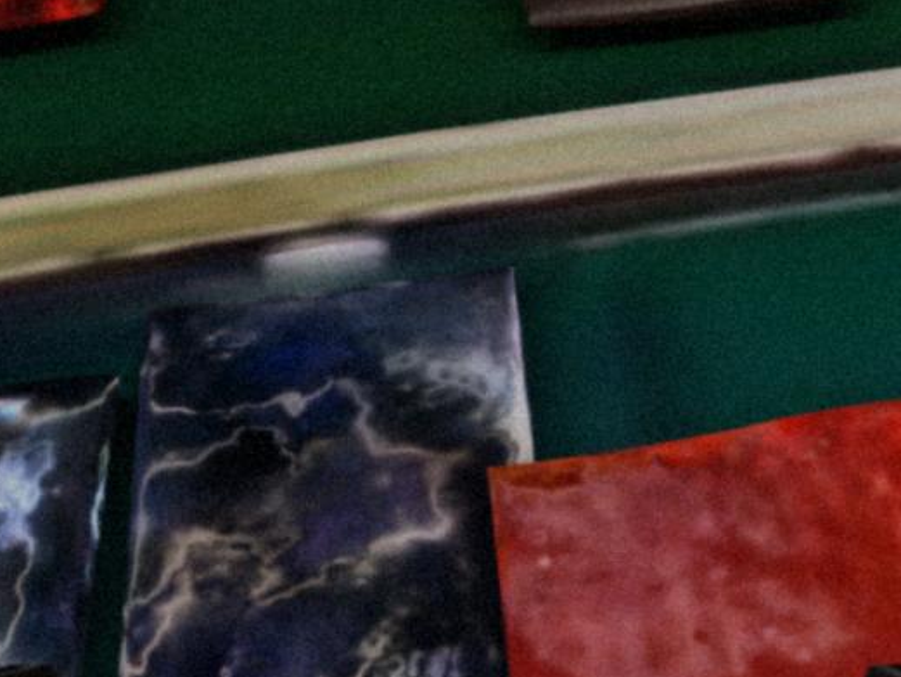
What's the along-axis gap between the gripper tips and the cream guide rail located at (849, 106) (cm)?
The remaining forward travel before the fingers are even with the cream guide rail located at (849, 106) is 15.6 centimetres.
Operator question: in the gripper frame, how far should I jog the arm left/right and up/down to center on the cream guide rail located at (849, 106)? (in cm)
The sideways and vertical offset from the gripper's axis to the cream guide rail located at (849, 106) is 7.6 centimetres to the right and 8.2 centimetres up.
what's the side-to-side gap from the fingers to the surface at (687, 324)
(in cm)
The arm's lateral step to align the jaws with the surface at (687, 324) is 3.6 centimetres to the right.
